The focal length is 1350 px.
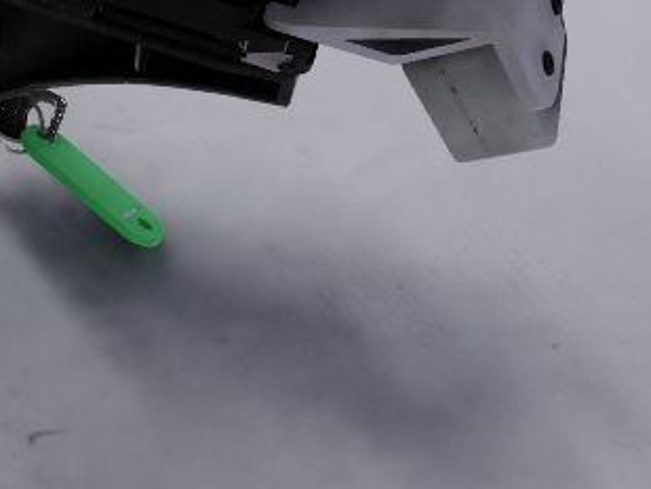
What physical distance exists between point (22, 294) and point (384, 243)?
110 millimetres

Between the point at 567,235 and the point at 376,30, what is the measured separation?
0.16 m

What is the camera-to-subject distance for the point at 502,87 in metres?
0.30

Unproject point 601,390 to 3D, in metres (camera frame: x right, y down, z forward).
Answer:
(0.077, 0.041, 0.374)

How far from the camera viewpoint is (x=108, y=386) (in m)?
0.35

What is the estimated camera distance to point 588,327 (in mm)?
393

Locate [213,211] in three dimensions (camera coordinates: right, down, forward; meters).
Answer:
(-0.034, -0.010, 0.410)

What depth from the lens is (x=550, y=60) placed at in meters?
0.31

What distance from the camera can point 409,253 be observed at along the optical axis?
1.337ft

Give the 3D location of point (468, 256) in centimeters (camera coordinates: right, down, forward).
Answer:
(4.4, 0.4, 41.1)

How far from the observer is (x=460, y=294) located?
0.40m

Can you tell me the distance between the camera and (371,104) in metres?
0.47

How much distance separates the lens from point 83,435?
337 millimetres

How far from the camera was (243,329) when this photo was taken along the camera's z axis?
0.37 meters

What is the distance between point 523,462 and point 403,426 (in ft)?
0.11

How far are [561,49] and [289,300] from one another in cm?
11.1

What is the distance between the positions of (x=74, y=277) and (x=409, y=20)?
0.14 metres

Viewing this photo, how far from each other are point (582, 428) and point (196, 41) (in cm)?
14.8
